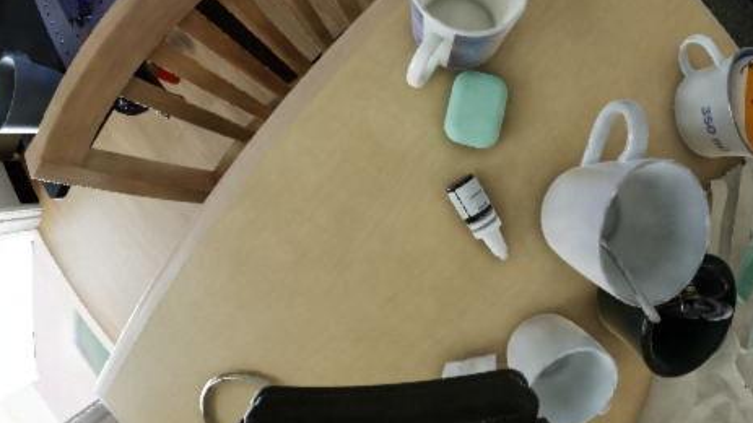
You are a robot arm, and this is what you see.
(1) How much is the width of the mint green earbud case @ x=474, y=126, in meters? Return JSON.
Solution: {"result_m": 0.043}
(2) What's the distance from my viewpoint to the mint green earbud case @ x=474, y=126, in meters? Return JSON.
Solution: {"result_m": 0.282}
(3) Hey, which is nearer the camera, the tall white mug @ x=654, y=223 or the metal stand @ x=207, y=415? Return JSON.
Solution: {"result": "tall white mug"}
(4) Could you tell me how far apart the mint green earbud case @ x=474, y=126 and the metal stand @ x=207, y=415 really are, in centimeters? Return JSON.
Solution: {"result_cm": 40.8}
